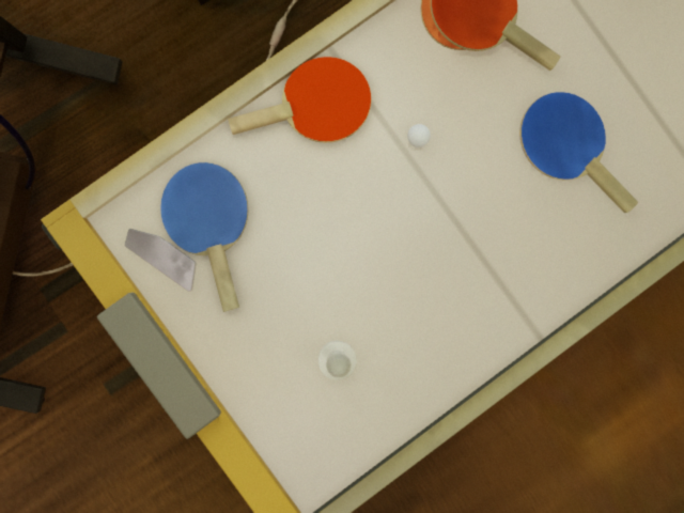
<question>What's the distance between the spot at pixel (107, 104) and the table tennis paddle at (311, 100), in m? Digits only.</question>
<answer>1.01</answer>
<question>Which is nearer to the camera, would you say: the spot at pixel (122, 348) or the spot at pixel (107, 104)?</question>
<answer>spot at pixel (122, 348)</answer>
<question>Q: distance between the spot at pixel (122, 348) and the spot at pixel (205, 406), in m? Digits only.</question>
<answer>0.17</answer>
